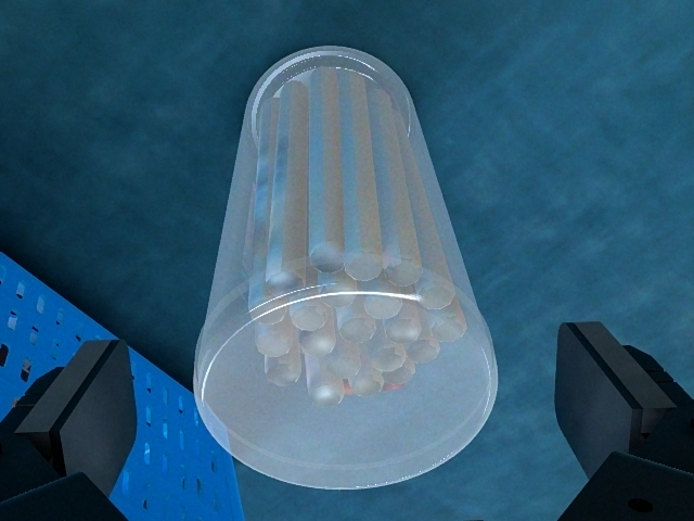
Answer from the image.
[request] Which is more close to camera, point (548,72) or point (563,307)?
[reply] point (548,72)
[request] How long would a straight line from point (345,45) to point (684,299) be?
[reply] 15.5 cm
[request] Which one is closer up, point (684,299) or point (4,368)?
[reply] point (4,368)
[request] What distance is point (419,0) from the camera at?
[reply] 20.6 cm
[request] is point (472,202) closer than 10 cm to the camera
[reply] nope
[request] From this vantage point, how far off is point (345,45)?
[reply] 21.3 cm
